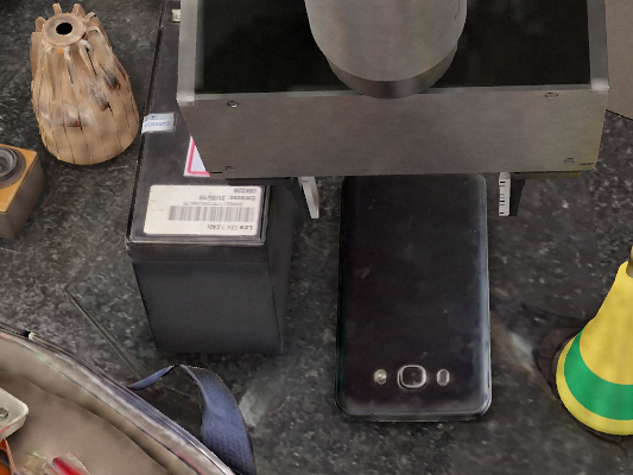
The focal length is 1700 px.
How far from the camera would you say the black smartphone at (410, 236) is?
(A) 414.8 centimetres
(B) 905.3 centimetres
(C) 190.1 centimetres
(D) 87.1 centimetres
D
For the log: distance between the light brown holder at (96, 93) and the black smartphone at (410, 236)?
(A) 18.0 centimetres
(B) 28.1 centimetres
A
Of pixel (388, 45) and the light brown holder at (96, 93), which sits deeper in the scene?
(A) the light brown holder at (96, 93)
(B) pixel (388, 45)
A
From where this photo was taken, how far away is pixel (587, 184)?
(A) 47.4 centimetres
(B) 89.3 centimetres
B
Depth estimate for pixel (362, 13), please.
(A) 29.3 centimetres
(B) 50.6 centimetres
B
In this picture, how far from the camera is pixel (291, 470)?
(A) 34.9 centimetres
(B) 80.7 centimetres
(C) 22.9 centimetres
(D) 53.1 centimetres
B
